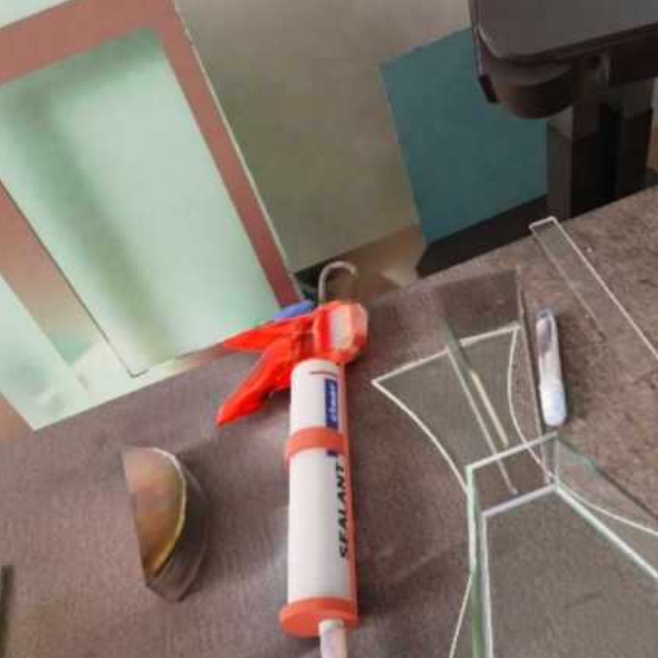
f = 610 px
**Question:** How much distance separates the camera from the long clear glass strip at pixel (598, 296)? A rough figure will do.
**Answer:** 0.54 meters

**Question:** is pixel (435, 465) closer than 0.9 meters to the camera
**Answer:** yes

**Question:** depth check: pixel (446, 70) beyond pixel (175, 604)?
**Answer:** yes

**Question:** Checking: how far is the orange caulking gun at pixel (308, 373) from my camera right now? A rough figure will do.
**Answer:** 0.52 meters

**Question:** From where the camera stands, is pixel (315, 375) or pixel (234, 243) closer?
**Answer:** pixel (315, 375)

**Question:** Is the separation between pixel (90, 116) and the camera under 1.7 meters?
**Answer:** yes

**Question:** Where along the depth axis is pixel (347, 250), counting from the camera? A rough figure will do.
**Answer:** 1.92 meters

